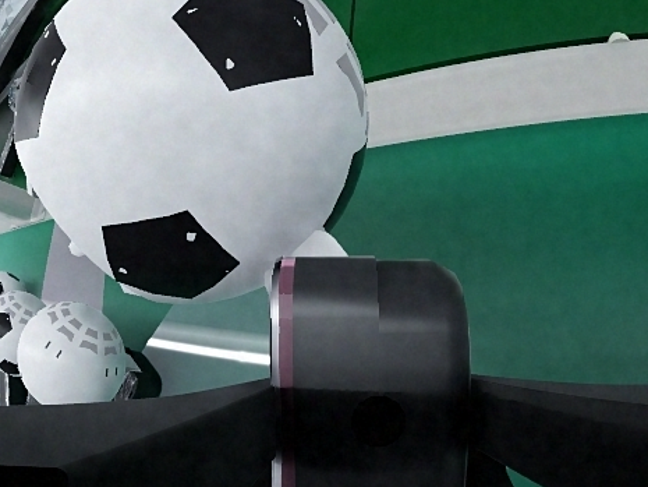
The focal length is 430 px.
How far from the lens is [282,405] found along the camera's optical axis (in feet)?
0.166

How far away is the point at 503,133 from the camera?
7.24 inches

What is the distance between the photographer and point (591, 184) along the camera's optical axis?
157mm

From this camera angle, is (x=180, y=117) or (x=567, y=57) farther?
(x=567, y=57)

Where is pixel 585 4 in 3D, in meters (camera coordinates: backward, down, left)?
(-0.176, -0.127, -0.139)

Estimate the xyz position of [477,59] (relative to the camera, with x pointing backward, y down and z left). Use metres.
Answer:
(-0.207, -0.099, -0.082)

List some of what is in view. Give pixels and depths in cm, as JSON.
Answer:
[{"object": "soccer ball fan", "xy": [198, 62], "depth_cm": 4.6}]

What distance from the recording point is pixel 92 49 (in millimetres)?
44

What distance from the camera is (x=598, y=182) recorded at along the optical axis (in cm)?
15.5

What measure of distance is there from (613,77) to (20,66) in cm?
125.4

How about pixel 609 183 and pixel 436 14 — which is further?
pixel 436 14

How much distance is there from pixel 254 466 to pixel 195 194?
3.1cm

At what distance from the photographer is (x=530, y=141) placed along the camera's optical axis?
176 mm

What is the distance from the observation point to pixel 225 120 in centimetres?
4.8

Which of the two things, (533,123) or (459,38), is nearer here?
(533,123)

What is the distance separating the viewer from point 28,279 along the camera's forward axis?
16.81 inches

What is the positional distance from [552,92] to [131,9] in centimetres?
19.0

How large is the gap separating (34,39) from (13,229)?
29.06 inches
